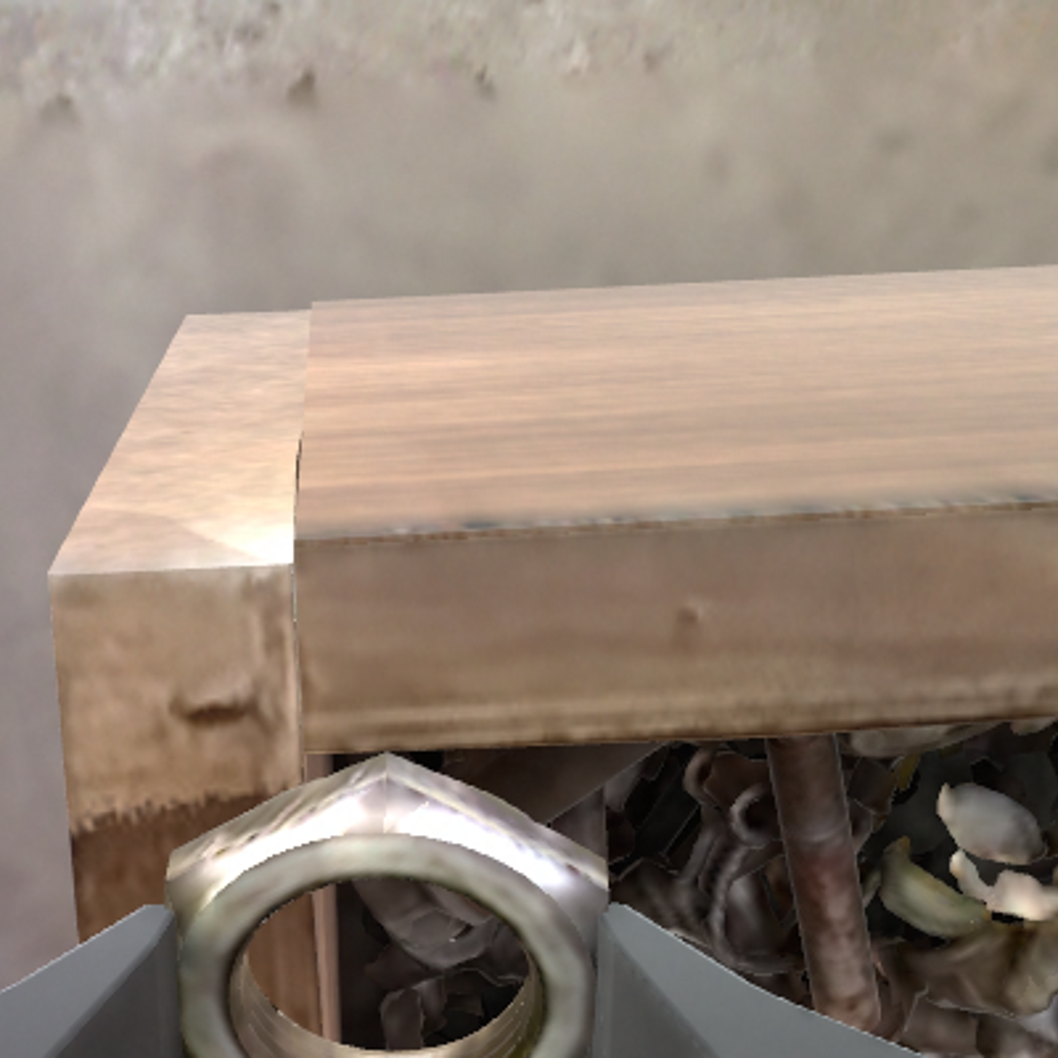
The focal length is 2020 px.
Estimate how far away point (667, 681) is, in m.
0.21
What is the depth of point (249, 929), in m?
0.16
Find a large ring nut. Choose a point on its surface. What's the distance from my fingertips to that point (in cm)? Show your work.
Where the fingertips would meet: at (386, 973), depth ≈ 16.6 cm
Large ring nut: at (554, 1003), depth ≈ 16.0 cm
Ahead = object depth - fingertip depth = 16.0 - 16.6 = -0.6 cm
Right of the fingertips ≈ 1.3 cm
Down from the fingertips ≈ 0.1 cm
Distance = √(ahead² + right² + down²) = √((-0.6)² + 1.3² + 0.1²) = 1.4 cm
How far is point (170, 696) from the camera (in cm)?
20.3
